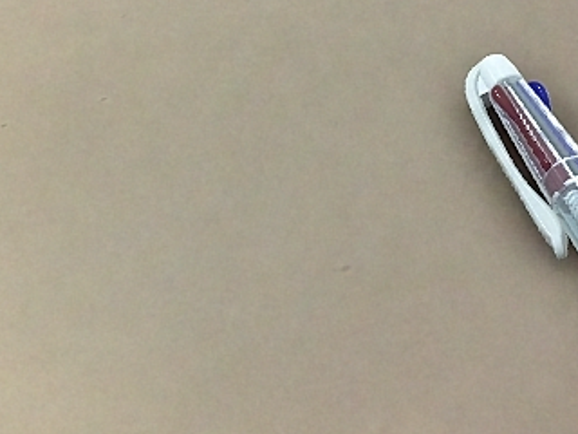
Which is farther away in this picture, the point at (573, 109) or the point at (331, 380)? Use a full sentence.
Of the point at (573, 109) and the point at (331, 380), the more remote from the camera is the point at (573, 109).
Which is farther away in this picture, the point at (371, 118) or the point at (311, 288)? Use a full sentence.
Of the point at (371, 118) and the point at (311, 288), the more remote from the camera is the point at (371, 118).
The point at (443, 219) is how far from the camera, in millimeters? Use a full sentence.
The camera sees the point at (443, 219) at a depth of 185 millimeters.
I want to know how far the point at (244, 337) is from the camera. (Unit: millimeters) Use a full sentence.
Seen from the camera, the point at (244, 337) lies at a depth of 172 millimeters.
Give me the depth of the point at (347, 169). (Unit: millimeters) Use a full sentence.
From the viewpoint of this photo, the point at (347, 169) is 198 millimeters away.
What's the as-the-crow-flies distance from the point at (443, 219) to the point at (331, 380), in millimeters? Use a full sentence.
The 3D distance between the point at (443, 219) and the point at (331, 380) comes to 39 millimeters.
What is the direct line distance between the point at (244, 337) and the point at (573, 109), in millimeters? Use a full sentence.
From the point at (244, 337) to the point at (573, 109) it is 81 millimeters.
